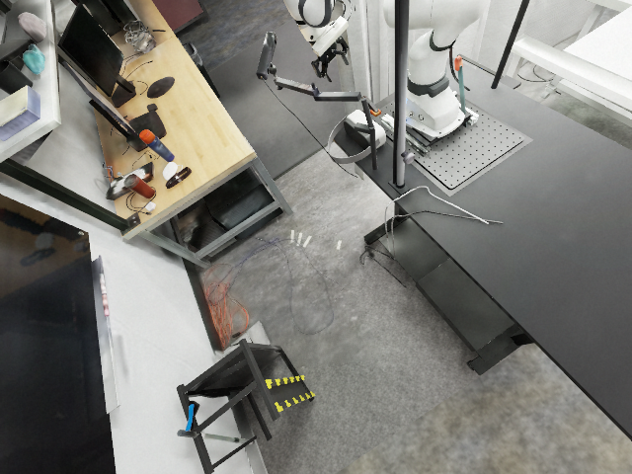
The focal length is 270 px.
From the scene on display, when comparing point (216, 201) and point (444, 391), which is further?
point (216, 201)

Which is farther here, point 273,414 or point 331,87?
point 331,87

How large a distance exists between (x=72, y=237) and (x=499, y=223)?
5.583 feet

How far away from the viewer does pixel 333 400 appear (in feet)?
5.325

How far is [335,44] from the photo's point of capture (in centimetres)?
100.8

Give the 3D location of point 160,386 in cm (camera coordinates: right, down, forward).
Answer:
(-71.0, 68.3, 124.1)

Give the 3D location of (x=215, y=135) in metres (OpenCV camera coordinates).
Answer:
(-0.643, -0.649, 1.743)

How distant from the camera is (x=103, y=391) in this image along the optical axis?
95.4cm

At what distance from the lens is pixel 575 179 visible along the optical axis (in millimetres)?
809

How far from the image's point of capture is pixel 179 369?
4.634ft

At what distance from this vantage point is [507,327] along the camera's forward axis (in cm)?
139.8

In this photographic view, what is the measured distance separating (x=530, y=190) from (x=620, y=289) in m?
0.329

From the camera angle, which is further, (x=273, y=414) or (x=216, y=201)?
(x=216, y=201)

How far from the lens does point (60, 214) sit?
130.2cm

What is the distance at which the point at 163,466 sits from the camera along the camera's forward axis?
1.035 metres

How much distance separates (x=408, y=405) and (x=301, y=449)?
2.169 feet

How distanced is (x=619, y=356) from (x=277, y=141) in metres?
2.569
